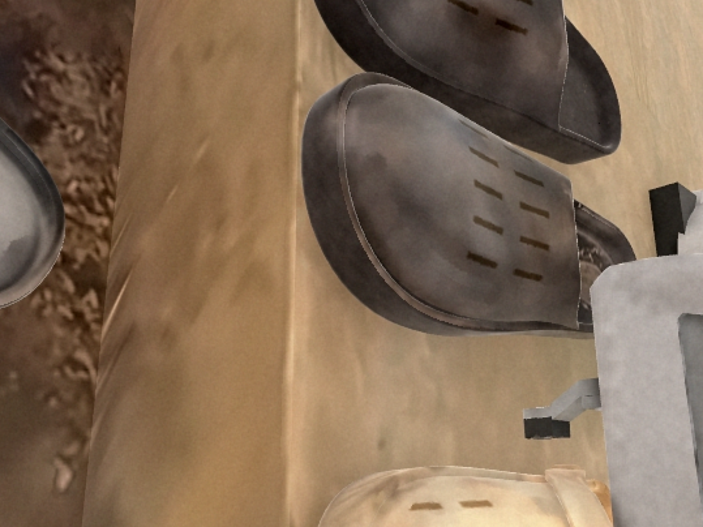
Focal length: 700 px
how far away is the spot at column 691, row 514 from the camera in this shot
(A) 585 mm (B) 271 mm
B
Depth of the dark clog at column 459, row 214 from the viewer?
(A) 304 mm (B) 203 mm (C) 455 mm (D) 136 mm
A
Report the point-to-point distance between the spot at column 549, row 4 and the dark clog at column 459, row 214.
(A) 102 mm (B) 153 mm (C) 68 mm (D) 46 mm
B
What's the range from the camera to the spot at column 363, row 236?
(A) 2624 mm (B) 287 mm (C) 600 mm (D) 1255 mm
B
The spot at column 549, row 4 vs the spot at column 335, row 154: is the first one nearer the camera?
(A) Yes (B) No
B
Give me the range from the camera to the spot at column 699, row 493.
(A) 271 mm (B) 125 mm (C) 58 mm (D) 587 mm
A
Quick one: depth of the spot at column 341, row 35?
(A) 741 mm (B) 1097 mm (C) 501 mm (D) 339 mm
D
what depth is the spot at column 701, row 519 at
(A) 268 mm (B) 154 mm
A
